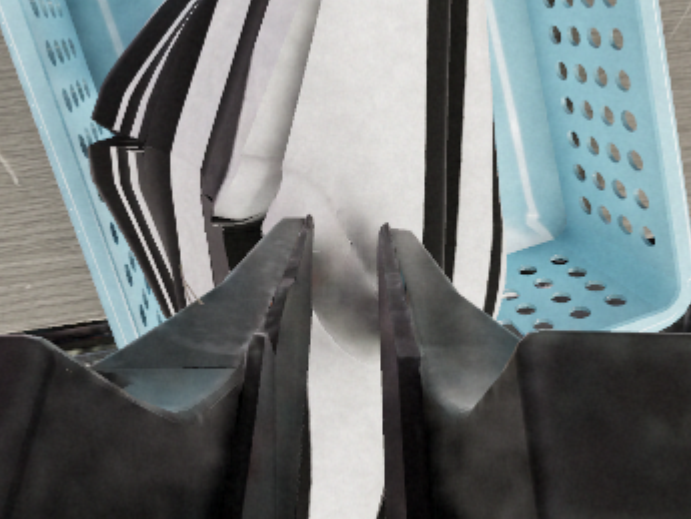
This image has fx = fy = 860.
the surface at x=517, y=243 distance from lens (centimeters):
40.0
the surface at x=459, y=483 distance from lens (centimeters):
5.8
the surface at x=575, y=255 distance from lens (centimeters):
38.3
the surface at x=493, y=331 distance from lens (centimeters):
9.6
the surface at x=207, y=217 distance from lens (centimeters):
17.0
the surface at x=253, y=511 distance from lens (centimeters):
8.2
